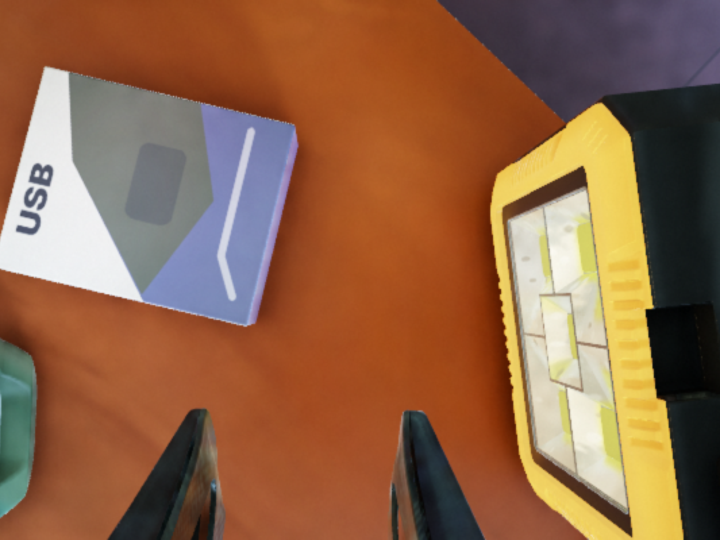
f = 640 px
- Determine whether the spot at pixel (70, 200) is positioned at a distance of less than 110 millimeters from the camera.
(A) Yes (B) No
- B
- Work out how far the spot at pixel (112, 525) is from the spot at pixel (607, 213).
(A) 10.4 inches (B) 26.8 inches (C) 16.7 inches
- A
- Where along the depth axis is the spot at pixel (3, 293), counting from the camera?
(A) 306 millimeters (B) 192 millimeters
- A
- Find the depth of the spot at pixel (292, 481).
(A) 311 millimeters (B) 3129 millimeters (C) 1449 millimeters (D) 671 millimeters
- A
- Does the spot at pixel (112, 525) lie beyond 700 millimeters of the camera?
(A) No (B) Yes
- A
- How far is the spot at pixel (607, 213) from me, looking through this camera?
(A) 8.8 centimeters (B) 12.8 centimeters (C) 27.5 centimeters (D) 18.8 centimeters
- D
